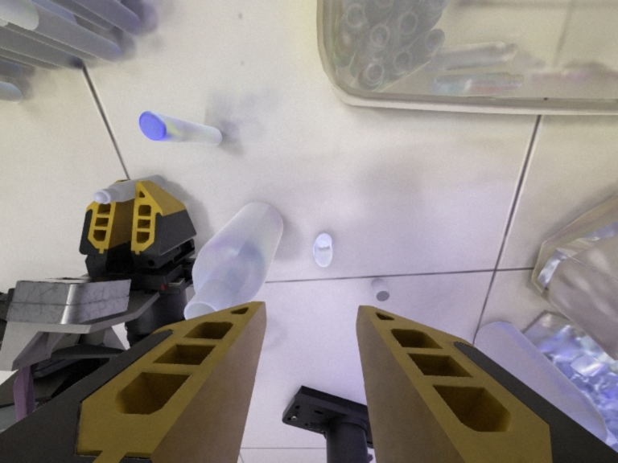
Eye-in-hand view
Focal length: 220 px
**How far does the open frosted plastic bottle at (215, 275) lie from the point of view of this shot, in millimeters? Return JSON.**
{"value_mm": 132}

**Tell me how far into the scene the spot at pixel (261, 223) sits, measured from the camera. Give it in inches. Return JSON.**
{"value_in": 7.4}

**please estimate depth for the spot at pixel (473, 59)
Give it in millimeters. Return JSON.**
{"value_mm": 163}

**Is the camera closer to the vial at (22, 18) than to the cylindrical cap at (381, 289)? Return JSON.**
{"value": true}

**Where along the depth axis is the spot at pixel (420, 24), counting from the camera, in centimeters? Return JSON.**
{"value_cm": 12.8}

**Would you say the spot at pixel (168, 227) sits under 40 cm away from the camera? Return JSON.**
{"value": true}

